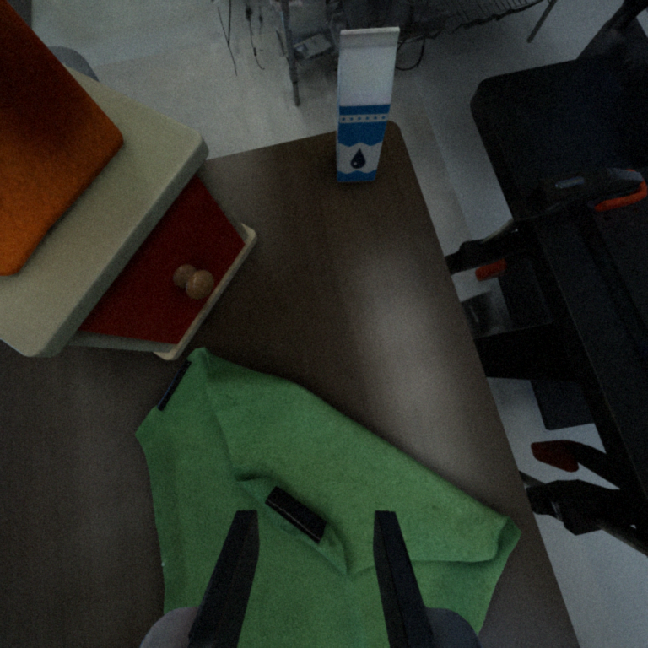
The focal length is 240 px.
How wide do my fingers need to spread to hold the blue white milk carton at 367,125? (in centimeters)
4.1 centimeters
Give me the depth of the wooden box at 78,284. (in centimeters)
12.2 centimeters
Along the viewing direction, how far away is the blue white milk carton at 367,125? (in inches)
7.6 inches
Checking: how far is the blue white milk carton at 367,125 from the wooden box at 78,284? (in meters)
0.223 meters
